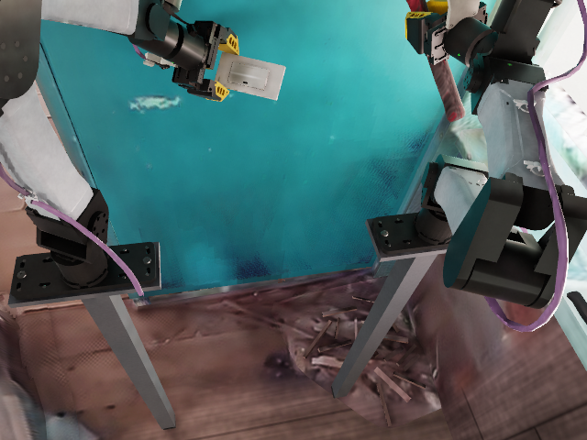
depth from camera for pixel (320, 170)
Use a full sentence.
Pixel (320, 170) has a depth from the camera of 127.0 cm.
What's the difference between how far pixel (419, 167) is and how far the white rectangular panel at pixel (251, 79) is from the camera? Use a full sentence.
The distance from the camera to pixel (419, 167) exceeds that to the white rectangular panel at pixel (251, 79) by 58.3 cm.
What is the depth value of pixel (510, 132)? Use a full sentence.
The range from the camera to pixel (510, 132) is 47.6 cm.
